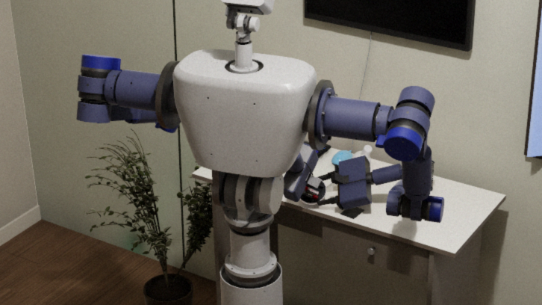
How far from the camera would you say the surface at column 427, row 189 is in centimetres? 275 centimetres
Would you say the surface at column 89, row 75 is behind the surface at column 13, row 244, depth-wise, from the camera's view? No
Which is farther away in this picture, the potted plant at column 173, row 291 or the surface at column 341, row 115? The potted plant at column 173, row 291
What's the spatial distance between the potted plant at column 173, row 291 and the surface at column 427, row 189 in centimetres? 135 centimetres
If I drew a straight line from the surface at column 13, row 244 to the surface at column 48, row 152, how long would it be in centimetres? 41 centimetres
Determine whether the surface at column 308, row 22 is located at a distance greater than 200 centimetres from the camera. Yes
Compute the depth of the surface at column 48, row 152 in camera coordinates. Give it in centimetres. 449 centimetres
